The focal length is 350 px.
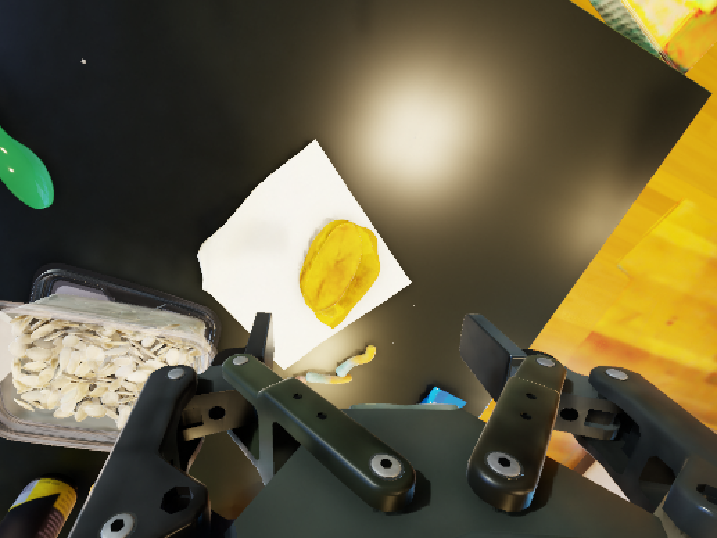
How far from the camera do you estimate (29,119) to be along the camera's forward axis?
0.802 ft

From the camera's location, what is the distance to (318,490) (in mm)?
69

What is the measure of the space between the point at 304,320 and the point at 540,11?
32.2 cm

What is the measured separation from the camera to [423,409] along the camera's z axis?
99 mm

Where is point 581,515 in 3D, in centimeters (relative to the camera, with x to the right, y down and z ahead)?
(4.2, 4.9, 7.3)

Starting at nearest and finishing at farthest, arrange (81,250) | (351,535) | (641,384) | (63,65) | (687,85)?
(351,535) < (641,384) < (63,65) < (81,250) < (687,85)

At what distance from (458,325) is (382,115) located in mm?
230

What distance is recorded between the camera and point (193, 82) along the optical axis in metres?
0.265

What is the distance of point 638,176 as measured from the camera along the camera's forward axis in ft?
1.263

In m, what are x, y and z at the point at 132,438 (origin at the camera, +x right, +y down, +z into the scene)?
(-0.053, 0.039, 0.072)

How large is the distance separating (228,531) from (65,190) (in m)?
0.322

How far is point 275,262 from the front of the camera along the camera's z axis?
0.328 meters

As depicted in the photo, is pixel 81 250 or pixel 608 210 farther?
pixel 608 210

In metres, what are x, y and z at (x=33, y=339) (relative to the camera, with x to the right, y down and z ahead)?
(-0.272, 0.059, 0.253)

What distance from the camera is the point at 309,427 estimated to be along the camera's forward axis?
76mm

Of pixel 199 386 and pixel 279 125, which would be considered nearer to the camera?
pixel 199 386

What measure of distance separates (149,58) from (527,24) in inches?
11.53

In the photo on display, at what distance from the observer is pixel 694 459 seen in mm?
88

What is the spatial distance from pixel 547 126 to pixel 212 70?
11.26 inches

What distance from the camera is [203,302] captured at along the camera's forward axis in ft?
1.072

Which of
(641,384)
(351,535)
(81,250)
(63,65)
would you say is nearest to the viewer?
(351,535)

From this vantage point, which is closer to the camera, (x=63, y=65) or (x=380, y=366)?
(x=63, y=65)

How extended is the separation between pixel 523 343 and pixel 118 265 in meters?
0.438
